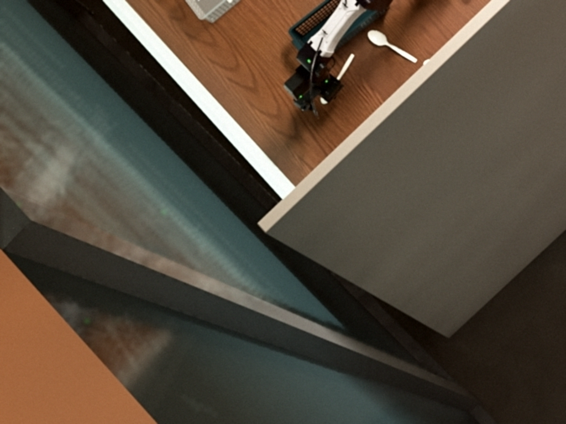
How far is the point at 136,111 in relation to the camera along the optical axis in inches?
175.75

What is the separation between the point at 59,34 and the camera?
14.873ft

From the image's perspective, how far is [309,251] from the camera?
337.6cm

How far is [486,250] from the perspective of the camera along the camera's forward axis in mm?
4467

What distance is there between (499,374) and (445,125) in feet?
5.84

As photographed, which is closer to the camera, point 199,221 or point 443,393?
point 199,221

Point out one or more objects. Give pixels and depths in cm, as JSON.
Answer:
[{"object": "dark plastic container", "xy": [318, 27], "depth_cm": 455.0}, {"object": "plastic spoon", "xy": [372, 36], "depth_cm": 449.2}]

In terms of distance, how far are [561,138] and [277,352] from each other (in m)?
1.55

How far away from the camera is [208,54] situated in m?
4.64

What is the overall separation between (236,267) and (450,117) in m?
0.57

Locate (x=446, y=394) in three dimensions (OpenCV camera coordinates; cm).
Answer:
(46.6, 52.1, 438.9)

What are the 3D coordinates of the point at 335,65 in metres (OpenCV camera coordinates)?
(0.153, -0.429, 4.515)

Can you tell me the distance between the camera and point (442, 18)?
14.594ft

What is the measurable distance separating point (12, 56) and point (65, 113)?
0.659 feet

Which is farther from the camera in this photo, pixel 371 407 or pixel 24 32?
pixel 24 32

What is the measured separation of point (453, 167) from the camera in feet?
11.92

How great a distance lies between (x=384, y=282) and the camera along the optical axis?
3.98 meters

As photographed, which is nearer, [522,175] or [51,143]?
[51,143]
